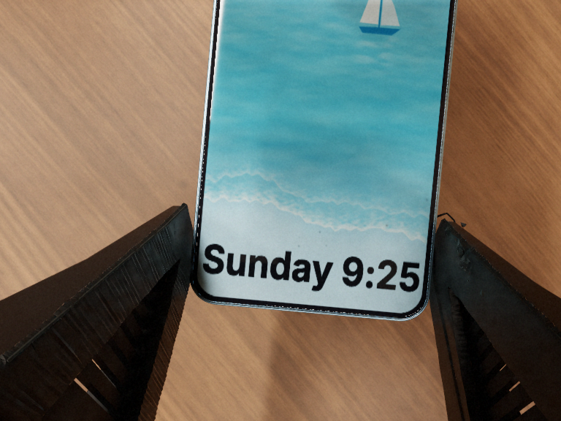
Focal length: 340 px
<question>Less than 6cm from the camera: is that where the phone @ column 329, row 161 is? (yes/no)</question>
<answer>No.</answer>
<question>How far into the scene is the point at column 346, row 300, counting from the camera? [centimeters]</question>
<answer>The point at column 346, row 300 is at a depth of 9.8cm.</answer>
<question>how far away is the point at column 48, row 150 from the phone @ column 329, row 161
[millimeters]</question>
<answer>The phone @ column 329, row 161 and the point at column 48, row 150 sit about 159mm from each other.</answer>
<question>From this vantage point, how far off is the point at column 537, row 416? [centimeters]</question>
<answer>The distance from the camera to the point at column 537, row 416 is 5.8cm.</answer>
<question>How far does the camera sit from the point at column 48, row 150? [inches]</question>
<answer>Relative to the camera, the point at column 48, row 150 sits at a depth of 7.4in.</answer>
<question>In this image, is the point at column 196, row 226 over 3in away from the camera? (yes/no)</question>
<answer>Yes.</answer>
